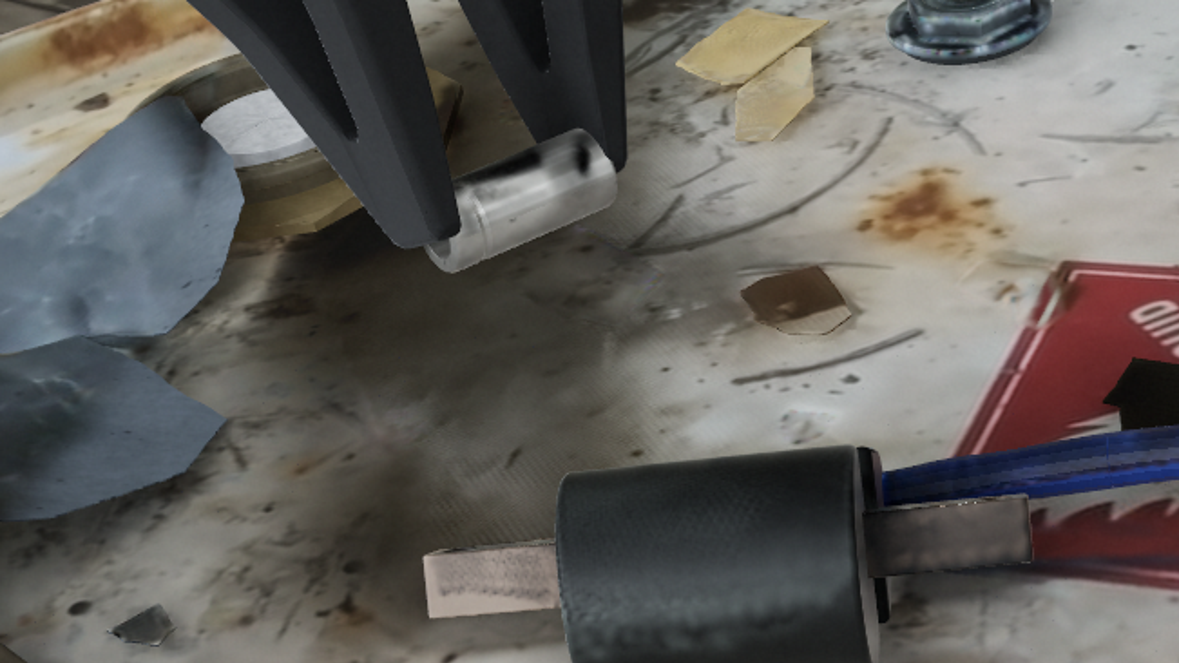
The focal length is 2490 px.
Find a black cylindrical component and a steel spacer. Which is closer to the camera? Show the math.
Black cylindrical component: at (658, 562), depth ~ 35.9 cm
Steel spacer: at (489, 220), depth ~ 30.3 cm
Comparison: 30.3 < 35.9
Closer: steel spacer
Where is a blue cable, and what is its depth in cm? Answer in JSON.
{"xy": [946, 477], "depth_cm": 38.7}
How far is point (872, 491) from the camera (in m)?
0.38
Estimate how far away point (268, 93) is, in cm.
56.4
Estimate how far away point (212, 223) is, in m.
0.52
